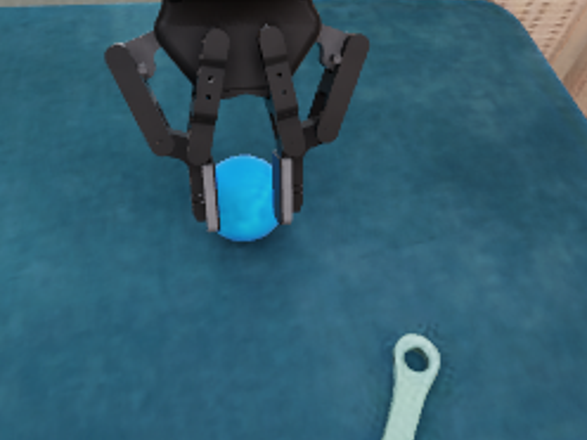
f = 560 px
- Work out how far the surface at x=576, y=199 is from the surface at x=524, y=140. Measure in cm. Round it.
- ~7 cm.
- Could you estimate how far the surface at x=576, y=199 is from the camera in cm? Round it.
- ~50 cm.
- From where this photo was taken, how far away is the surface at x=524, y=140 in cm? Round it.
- ~53 cm.
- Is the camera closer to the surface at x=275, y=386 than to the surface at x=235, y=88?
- Nope.
